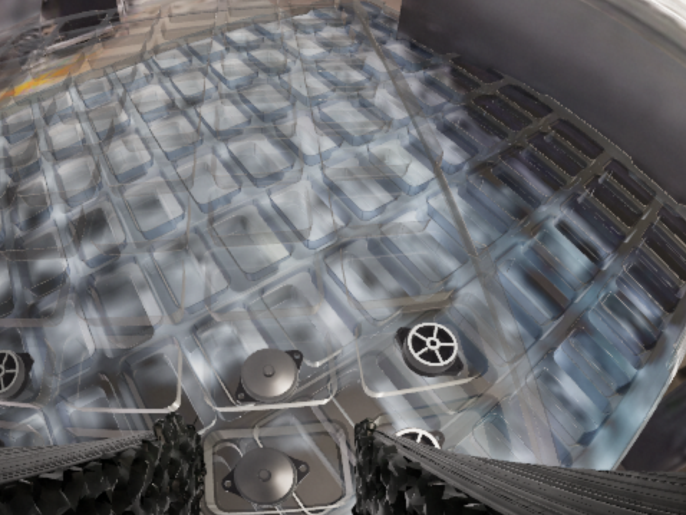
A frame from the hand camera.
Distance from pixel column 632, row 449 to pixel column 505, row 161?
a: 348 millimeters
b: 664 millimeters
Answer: a: 348 millimeters
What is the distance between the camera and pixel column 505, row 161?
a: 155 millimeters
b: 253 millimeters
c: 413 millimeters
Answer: b: 253 millimeters
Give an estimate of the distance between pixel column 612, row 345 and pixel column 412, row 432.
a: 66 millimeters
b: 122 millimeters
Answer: b: 122 millimeters
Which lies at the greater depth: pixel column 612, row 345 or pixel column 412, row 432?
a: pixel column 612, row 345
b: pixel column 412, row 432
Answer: a: pixel column 612, row 345
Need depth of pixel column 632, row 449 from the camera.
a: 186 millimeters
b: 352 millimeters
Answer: b: 352 millimeters
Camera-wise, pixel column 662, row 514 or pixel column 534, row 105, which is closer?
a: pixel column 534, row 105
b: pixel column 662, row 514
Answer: b: pixel column 662, row 514
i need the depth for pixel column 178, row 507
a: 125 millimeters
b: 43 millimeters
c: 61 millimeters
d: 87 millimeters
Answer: c: 61 millimeters
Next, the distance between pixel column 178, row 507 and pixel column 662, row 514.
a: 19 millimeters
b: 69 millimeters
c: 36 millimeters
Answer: b: 69 millimeters
